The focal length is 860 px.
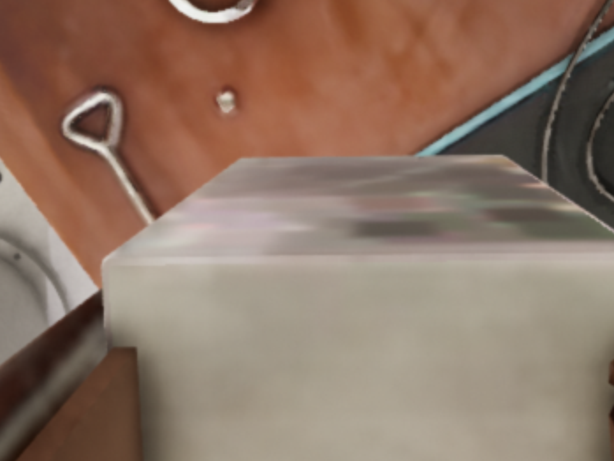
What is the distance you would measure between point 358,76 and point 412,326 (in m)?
0.321

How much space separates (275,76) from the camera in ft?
1.266

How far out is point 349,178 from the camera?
0.116 m

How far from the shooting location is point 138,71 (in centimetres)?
39.1

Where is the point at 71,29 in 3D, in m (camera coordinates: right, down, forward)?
(-0.104, -0.089, 0.389)

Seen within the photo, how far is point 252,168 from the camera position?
5.15 inches

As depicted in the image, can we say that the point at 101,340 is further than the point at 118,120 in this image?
No

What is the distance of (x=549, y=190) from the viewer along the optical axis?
10.2 cm

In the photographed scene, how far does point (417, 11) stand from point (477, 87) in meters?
0.043

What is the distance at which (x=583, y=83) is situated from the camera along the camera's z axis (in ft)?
1.218

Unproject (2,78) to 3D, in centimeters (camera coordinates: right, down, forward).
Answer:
(-13.6, -6.8, 39.6)

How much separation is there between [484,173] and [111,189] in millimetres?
306

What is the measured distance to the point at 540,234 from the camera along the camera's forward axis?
0.076 metres

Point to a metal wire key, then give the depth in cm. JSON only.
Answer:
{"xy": [111, 108], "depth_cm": 39.1}

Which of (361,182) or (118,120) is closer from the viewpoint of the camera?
(361,182)

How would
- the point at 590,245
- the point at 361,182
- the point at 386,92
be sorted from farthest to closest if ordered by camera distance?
the point at 386,92, the point at 361,182, the point at 590,245

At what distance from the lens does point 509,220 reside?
0.083 meters
